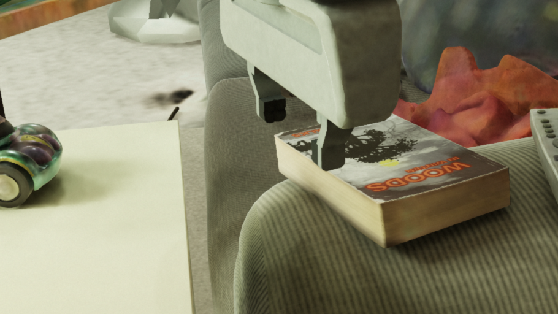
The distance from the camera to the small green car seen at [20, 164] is 48.5 centimeters.
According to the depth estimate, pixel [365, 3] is 46.9 centimeters from the camera.
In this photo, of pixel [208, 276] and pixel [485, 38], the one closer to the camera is pixel [485, 38].
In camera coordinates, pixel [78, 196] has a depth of 50.4 centimeters.
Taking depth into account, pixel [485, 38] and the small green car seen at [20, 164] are 110.8 centimeters apart.
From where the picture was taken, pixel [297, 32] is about 51.5 centimeters away.
